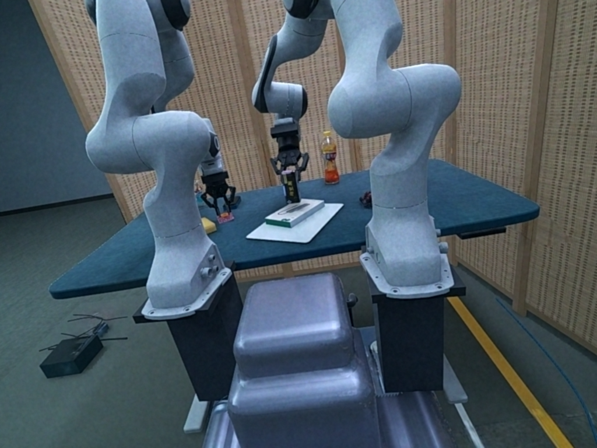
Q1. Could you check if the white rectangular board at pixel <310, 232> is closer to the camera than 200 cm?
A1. Yes

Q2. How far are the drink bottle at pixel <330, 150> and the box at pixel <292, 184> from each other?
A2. 37.5 cm

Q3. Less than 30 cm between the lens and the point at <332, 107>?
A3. No

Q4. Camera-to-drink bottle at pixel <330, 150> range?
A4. 132.6 cm

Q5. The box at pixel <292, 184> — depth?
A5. 103.4 cm

